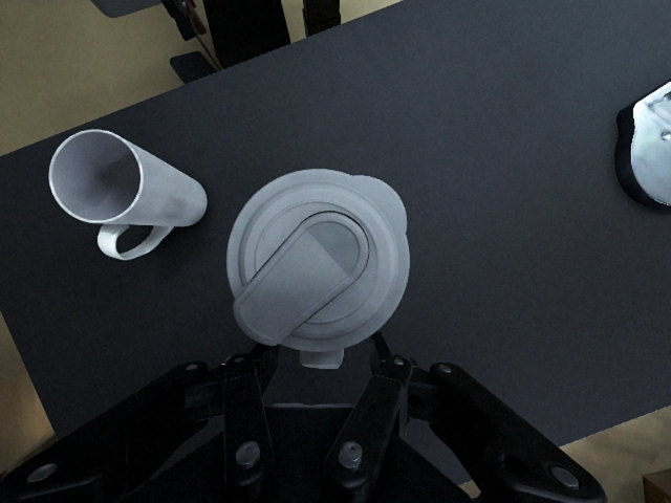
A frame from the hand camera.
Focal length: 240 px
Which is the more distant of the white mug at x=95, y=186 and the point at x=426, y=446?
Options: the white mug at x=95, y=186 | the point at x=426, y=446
the point at x=426, y=446
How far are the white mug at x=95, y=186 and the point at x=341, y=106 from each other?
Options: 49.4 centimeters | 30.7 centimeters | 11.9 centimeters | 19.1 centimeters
30.7 centimeters
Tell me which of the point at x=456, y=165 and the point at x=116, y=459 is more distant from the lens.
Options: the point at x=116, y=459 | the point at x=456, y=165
the point at x=456, y=165
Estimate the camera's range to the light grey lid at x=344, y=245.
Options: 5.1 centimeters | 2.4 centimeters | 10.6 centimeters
10.6 centimeters
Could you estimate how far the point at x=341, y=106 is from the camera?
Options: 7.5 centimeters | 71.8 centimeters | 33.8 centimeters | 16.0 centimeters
33.8 centimeters
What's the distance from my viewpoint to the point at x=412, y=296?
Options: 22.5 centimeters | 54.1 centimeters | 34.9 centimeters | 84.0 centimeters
34.9 centimeters
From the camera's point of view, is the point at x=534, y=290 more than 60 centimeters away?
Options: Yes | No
No
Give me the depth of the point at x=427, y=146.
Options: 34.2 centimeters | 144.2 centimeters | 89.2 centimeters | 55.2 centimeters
34.2 centimeters
